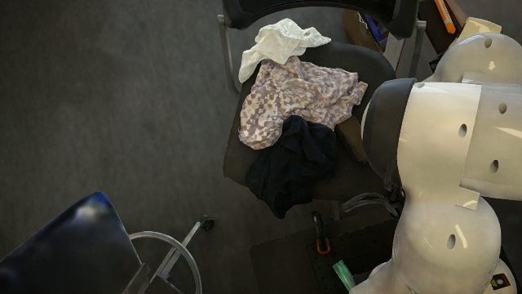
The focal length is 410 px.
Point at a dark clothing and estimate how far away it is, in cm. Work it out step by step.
Pixel: (277, 180)
Edges: (262, 199), (329, 127)
Span in pixels = sqrt((329 - 262)**2 + (199 - 127)**2) = 98 px
True span ~ 28.1 cm
Depth = focal length * true span / span in pixels = 410 * 28.1 / 98 = 117.6 cm
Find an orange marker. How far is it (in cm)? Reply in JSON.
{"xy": [446, 20], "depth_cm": 105.1}
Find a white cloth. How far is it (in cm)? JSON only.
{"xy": [291, 36], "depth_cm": 120.4}
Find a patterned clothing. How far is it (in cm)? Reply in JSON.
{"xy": [330, 100], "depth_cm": 116.6}
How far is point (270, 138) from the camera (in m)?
1.14
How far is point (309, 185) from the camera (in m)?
1.14
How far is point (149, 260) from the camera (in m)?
1.93
